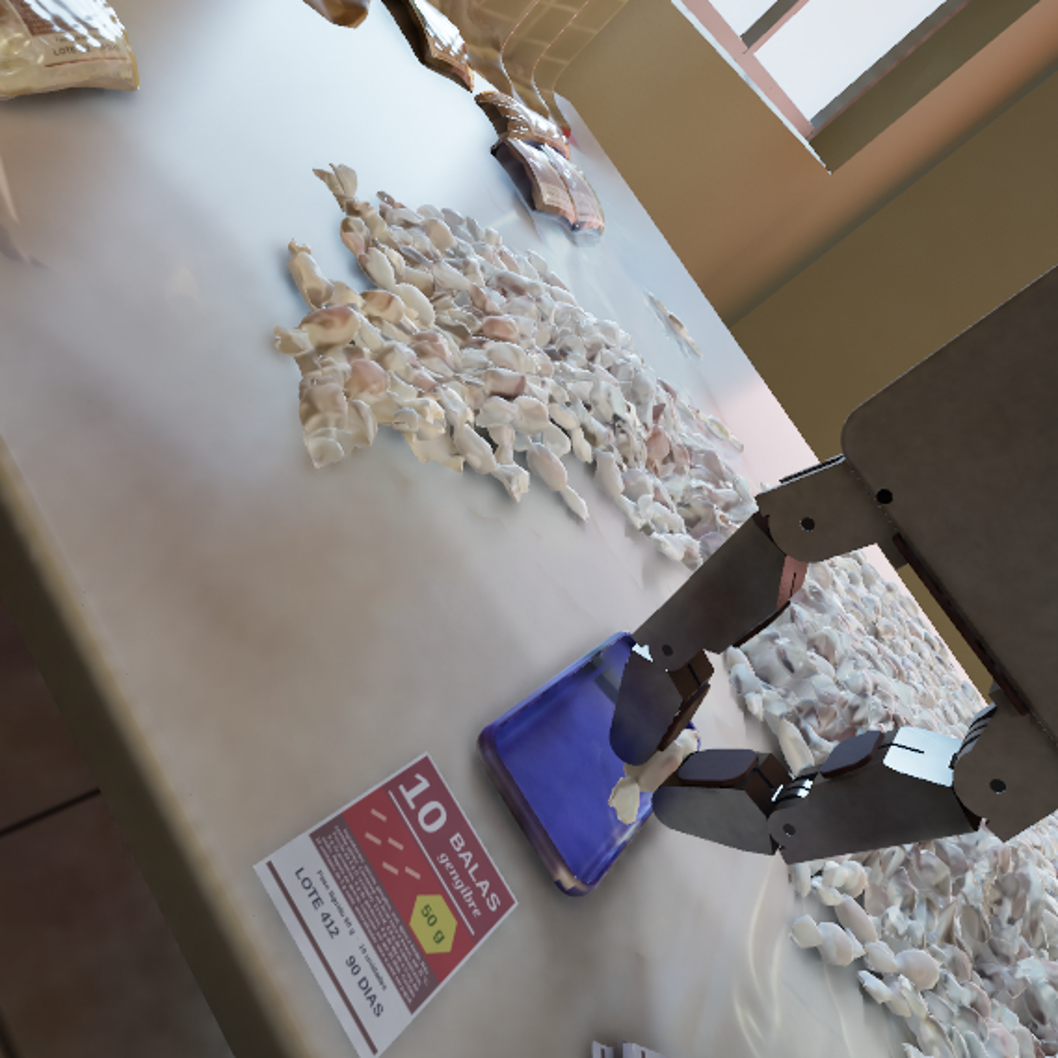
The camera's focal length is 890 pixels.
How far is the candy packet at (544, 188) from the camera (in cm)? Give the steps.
True size: about 10.3 cm
Endpoints: (509, 137), (571, 226)
Apparent size = sqrt((571 - 509)^2 + (226 - 137)^2) = 108 px
Distance from the camera = focal length * true size / apparent size = 890 * 10.3 / 108 = 84.9 cm
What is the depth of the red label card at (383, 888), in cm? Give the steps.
True size: about 6.7 cm
Endpoints: (337, 810), (442, 985)
Apparent size = sqrt((442 - 337)^2 + (985 - 810)^2) = 204 px
Distance from the camera = focal length * true size / apparent size = 890 * 6.7 / 204 = 29.2 cm
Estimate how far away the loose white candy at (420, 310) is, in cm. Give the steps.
True size: about 7.5 cm
Endpoints: (364, 254), (459, 349)
Apparent size = sqrt((459 - 364)^2 + (349 - 254)^2) = 134 px
Distance from the camera = focal length * true size / apparent size = 890 * 7.5 / 134 = 49.8 cm
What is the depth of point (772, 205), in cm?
210.3
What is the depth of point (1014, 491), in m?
0.272
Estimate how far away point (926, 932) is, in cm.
55.1
